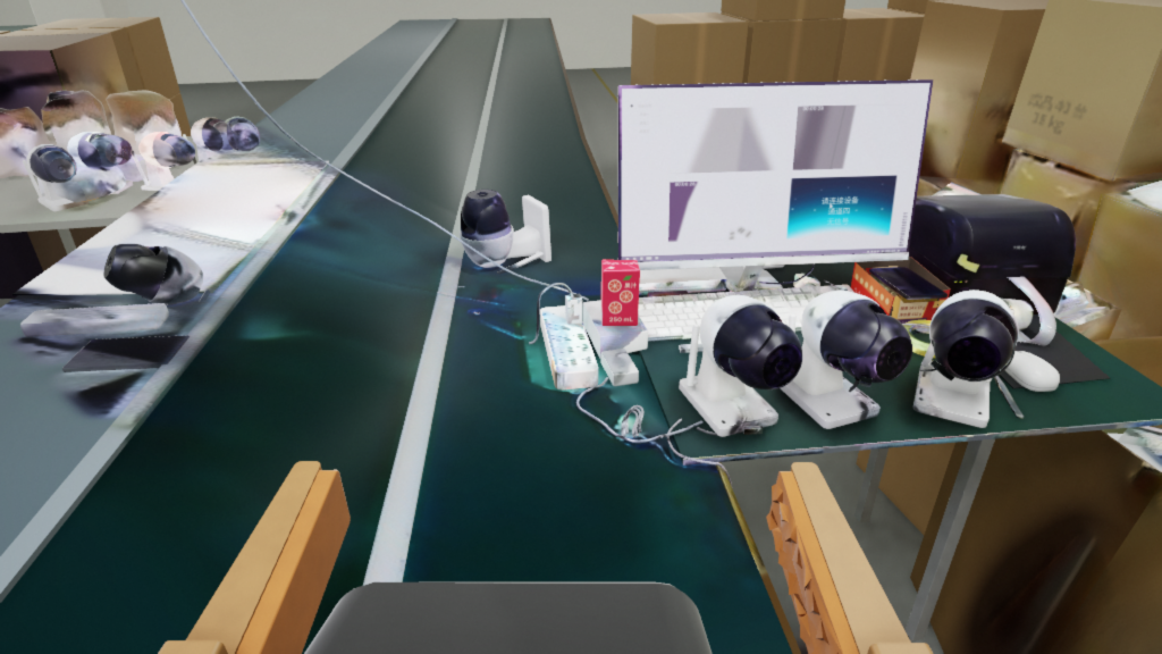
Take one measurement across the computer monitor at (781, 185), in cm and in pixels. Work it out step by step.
Actual span ≈ 55.1 cm
Opposite edges: (618, 189), (917, 183)
Apparent span = sqrt((917 - 618)^2 + (189 - 183)^2) = 299 px
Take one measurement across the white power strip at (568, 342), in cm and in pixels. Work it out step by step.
Actual span ≈ 7.9 cm
Opposite edges: (545, 348), (588, 338)
Apparent span = sqrt((588 - 545)^2 + (348 - 338)^2) = 44 px
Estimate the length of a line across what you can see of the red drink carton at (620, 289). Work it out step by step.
Actual span ≈ 11.8 cm
Opposite edges: (620, 260), (620, 325)
Apparent span = 325 - 260 = 65 px
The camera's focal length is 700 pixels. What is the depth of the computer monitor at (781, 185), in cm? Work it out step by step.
Depth = focal length * actual span / apparent span = 700 * 55.1 / 299 = 129.0 cm
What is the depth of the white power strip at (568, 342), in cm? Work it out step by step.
Depth = focal length * actual span / apparent span = 700 * 7.9 / 44 = 125.7 cm
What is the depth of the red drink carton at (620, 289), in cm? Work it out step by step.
Depth = focal length * actual span / apparent span = 700 * 11.8 / 65 = 127.1 cm
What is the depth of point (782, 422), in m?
1.080
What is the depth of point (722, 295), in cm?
139.0
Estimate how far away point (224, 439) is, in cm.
107.0
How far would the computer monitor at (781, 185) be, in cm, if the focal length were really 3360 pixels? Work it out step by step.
Depth = focal length * actual span / apparent span = 3360 * 55.1 / 299 = 619.2 cm
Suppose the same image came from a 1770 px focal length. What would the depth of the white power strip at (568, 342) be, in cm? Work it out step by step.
Depth = focal length * actual span / apparent span = 1770 * 7.9 / 44 = 317.8 cm
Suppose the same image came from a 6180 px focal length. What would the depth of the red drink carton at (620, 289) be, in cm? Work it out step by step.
Depth = focal length * actual span / apparent span = 6180 * 11.8 / 65 = 1121.9 cm
